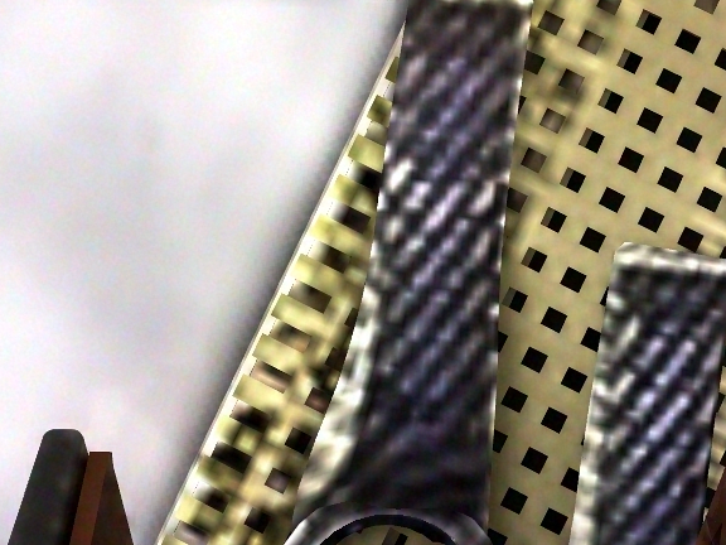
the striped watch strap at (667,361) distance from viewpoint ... 184 millimeters
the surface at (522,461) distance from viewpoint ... 195 millimeters
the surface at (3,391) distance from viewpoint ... 197 millimeters
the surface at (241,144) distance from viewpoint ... 197 millimeters
